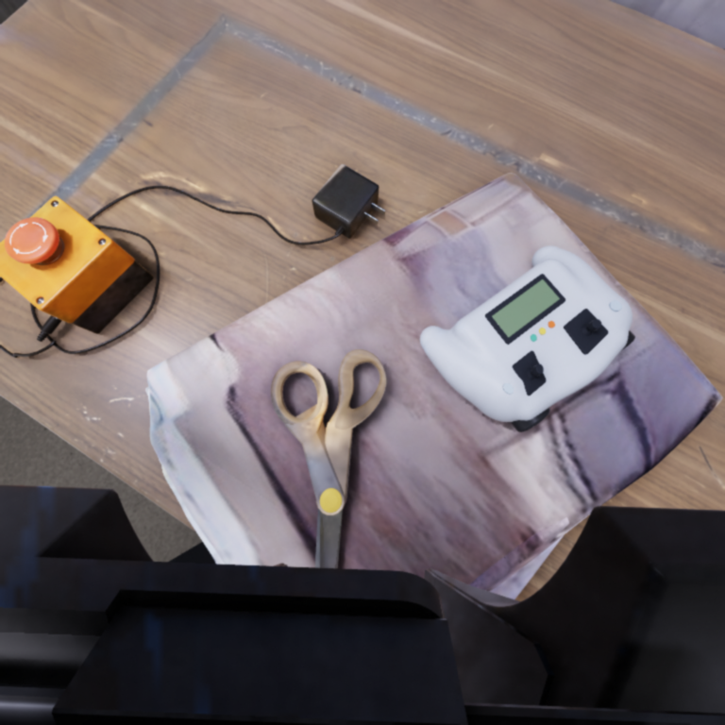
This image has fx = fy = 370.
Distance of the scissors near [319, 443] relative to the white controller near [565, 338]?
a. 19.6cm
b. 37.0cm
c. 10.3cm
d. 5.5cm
a
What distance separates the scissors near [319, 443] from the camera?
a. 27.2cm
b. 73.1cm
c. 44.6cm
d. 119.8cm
a
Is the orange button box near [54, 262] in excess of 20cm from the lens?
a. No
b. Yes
b
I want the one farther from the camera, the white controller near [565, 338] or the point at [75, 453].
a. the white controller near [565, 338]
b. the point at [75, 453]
b
